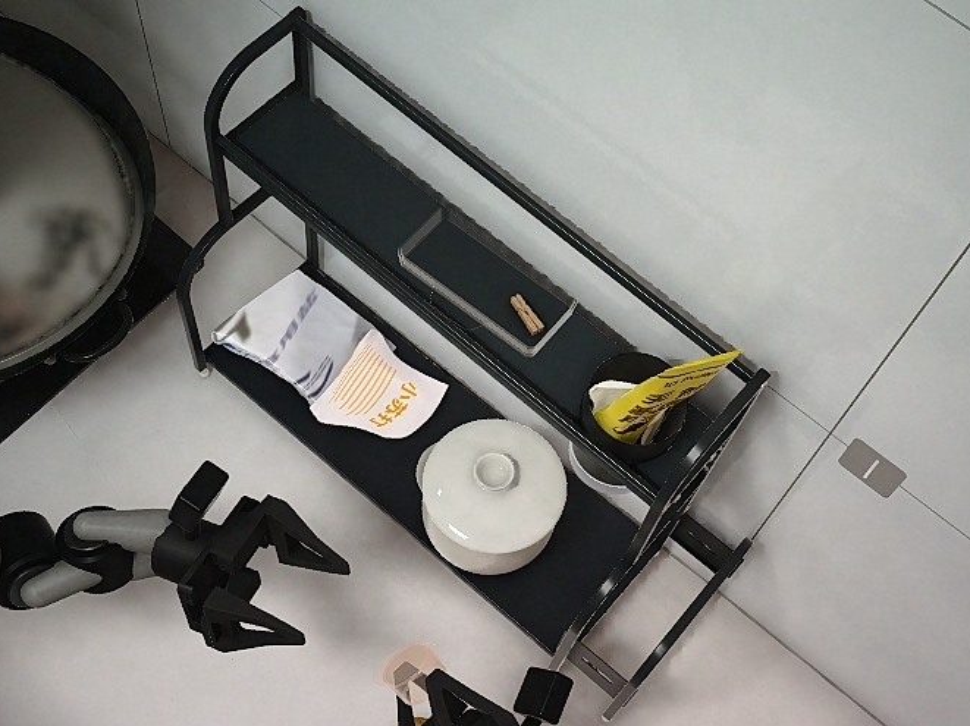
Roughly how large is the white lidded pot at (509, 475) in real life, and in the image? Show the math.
Actual size ≈ 13.7 cm
Edge pixels: (422, 486), (566, 486)
Size in pixels = 566 − 422 = 144 px
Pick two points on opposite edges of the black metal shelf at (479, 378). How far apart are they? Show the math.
Actual size ≈ 63.3 cm
Edge pixels: (208, 157), (725, 579)
Size in pixels = √((725 − 208)² + (579 − 157)²) = 667 px
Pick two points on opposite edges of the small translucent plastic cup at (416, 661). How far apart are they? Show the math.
Actual size ≈ 4.8 cm
Edge pixels: (394, 693), (431, 642)
Size in pixels = √((431 − 394)² + (693 − 642)²) = 63 px
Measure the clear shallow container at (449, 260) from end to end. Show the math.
Actual size ≈ 14.5 cm
Edge pixels: (410, 234), (552, 335)
Size in pixels = √((552 − 410)² + (335 − 234)²) = 174 px
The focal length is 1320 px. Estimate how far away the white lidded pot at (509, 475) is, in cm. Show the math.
Distance from the camera = focal length × actual size ÷ size in pixels = 1320 × 13.7 ÷ 144 = 125.6 cm
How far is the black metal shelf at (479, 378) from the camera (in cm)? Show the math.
Distance from the camera = focal length × actual size ÷ size in pixels = 1320 × 63.3 ÷ 667 = 125.3 cm
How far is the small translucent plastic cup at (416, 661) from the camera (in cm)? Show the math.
Distance from the camera = focal length × actual size ÷ size in pixels = 1320 × 4.8 ÷ 63 = 100.6 cm
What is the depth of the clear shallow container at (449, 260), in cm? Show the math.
Distance from the camera = focal length × actual size ÷ size in pixels = 1320 × 14.5 ÷ 174 = 110.0 cm
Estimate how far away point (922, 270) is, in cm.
82.5
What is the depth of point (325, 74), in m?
1.17
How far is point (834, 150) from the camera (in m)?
0.80
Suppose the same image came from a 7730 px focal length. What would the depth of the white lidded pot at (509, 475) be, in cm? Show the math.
Distance from the camera = focal length × actual size ÷ size in pixels = 7730 × 13.7 ÷ 144 = 735.4 cm
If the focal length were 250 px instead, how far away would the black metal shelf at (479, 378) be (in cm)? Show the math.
Distance from the camera = focal length × actual size ÷ size in pixels = 250 × 63.3 ÷ 667 = 23.7 cm
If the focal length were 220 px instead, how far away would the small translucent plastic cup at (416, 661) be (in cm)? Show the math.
Distance from the camera = focal length × actual size ÷ size in pixels = 220 × 4.8 ÷ 63 = 16.8 cm
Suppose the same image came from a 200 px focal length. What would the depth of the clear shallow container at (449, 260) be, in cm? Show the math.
Distance from the camera = focal length × actual size ÷ size in pixels = 200 × 14.5 ÷ 174 = 16.7 cm
